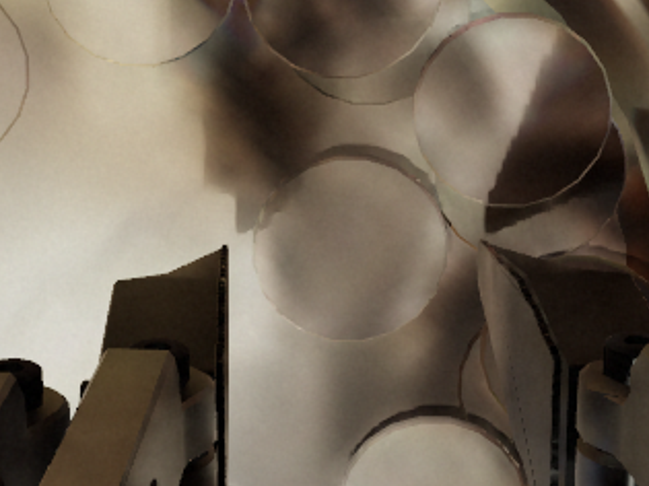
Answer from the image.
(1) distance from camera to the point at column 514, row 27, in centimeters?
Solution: Its depth is about 23.3 cm.
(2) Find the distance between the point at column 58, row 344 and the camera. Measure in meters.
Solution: Close to 0.246 m.
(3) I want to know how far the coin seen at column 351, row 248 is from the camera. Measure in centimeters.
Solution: I'd estimate 24.1 cm.
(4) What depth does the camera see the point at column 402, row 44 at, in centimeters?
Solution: It's 23.3 cm away.
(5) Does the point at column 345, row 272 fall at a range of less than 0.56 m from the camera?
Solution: Yep
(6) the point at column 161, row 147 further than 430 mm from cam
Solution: Nope
